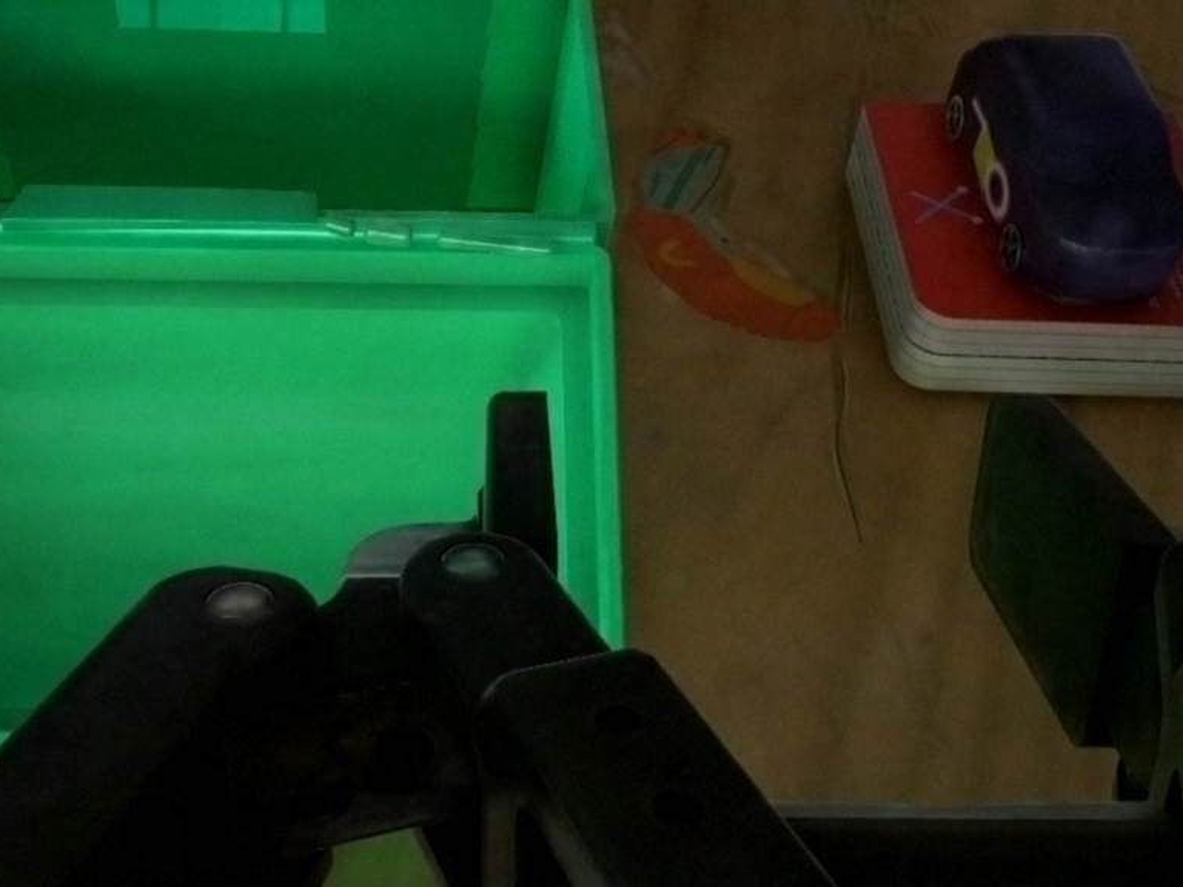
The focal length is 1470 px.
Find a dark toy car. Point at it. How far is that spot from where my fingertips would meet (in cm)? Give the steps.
Where the fingertips would meet: pixel (758, 454), depth: about 16.8 cm
Dark toy car: pixel (1066, 108), depth: about 28.0 cm
Forward = object depth - fingertip depth = 28.0 - 16.8 = 11.2 cm
Right of the fingertips: about 7.6 cm
Down from the fingertips: about -6.5 cm
Total distance = sqrt(forward^2 + right^2 + down^2) = sqrt(11.2^2 + 7.6^2 + (-6.5)^2) = 15.0 cm
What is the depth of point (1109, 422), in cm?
29.2
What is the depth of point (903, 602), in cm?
26.0
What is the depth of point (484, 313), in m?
0.23
